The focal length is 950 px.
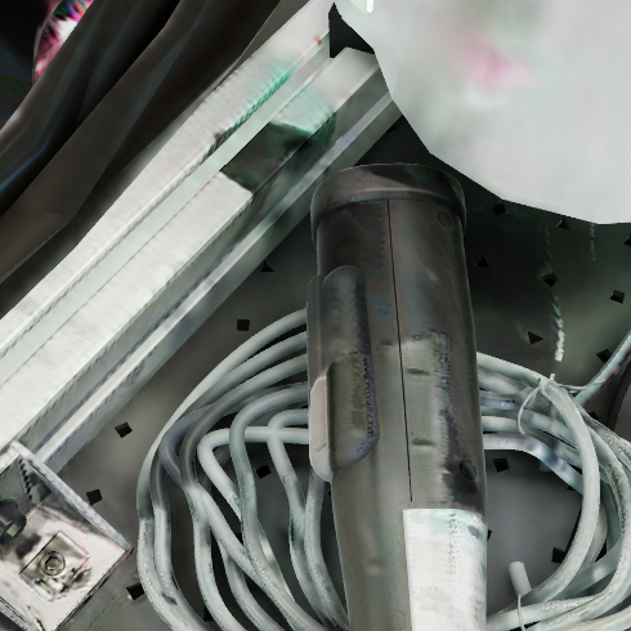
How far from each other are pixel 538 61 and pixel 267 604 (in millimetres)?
178

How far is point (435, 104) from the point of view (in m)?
0.299

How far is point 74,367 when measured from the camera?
0.950 ft

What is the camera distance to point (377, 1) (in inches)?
12.45

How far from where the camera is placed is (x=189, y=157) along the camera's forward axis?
32.8 centimetres

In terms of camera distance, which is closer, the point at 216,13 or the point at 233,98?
the point at 216,13

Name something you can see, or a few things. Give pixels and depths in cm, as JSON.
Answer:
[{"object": "handheld controller", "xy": [411, 488], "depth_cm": 25.4}, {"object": "grey cable", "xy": [614, 580], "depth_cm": 25.9}]

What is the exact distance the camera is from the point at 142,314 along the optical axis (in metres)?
0.302

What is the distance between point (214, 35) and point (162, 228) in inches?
10.50

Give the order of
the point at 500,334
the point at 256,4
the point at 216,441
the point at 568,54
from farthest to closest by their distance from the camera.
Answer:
1. the point at 500,334
2. the point at 216,441
3. the point at 568,54
4. the point at 256,4

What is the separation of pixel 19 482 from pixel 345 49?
0.186 metres

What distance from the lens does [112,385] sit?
0.313m

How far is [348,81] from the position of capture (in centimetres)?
34.2

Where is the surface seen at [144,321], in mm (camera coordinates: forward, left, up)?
(305, 54, -2)

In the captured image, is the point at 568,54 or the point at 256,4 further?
the point at 568,54

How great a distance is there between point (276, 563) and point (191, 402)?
0.203 feet

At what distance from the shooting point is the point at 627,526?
26.5cm

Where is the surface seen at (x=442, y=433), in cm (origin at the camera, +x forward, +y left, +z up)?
(26.3, -3.6, -3.3)
